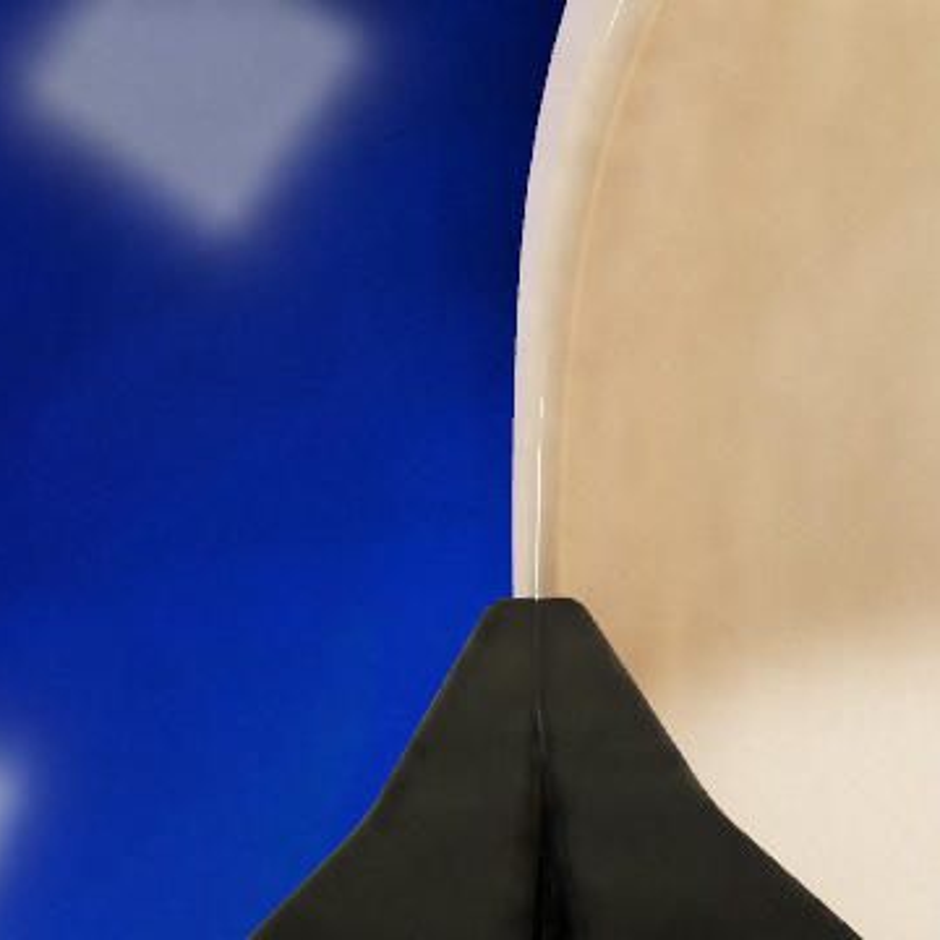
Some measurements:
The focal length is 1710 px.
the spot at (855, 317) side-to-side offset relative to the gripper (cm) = right by 2.5
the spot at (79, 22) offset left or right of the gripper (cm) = left by 3.8
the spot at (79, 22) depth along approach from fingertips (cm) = 5.6
